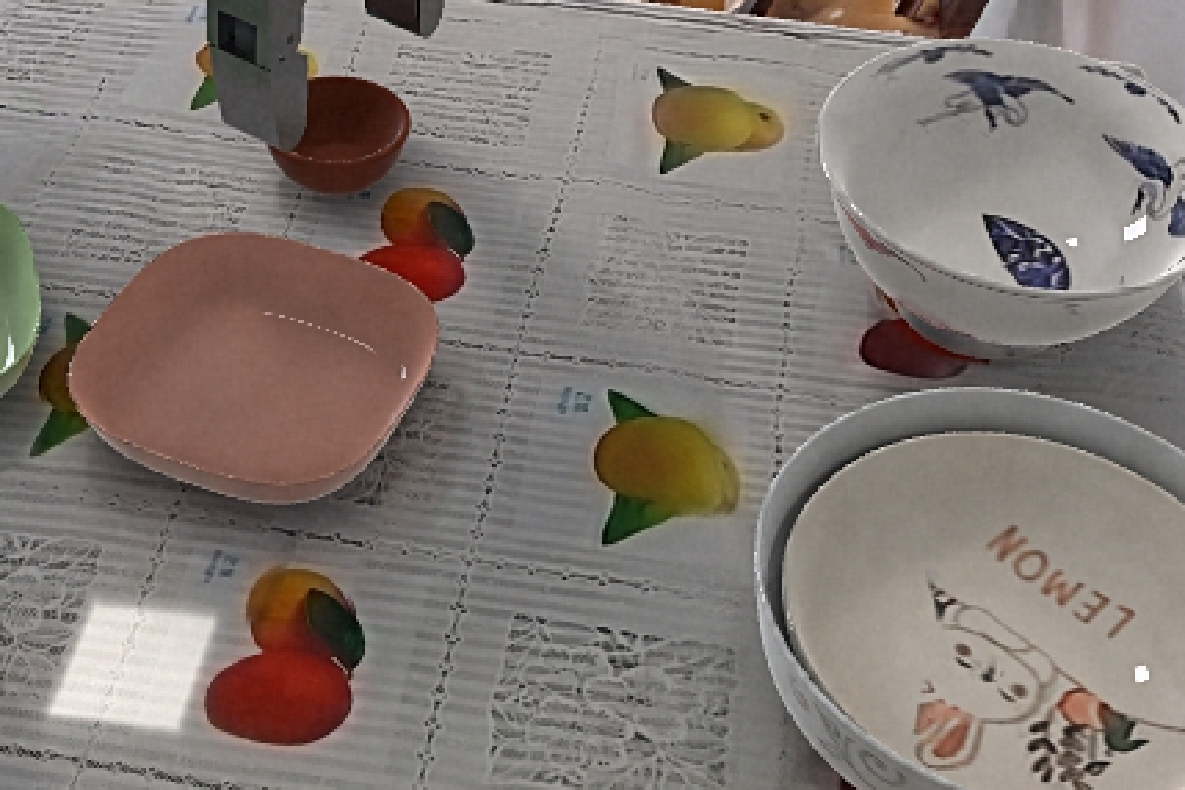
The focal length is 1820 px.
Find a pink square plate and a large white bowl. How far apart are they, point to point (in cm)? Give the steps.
Pink square plate: at (316, 401), depth ≈ 80.7 cm
Large white bowl: at (882, 421), depth ≈ 72.6 cm
Offset in the image plane ≈ 23.3 cm
Depth offset = 80.7 - 72.6 = 8.1 cm
Straight-line distance = sqrt(offset in the image plane^2 + depth offset^2) = sqrt(23.3^2 + 8.1^2) = 24.7 cm
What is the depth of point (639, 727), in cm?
69.9
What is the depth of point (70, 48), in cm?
98.7
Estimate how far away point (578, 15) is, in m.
1.027
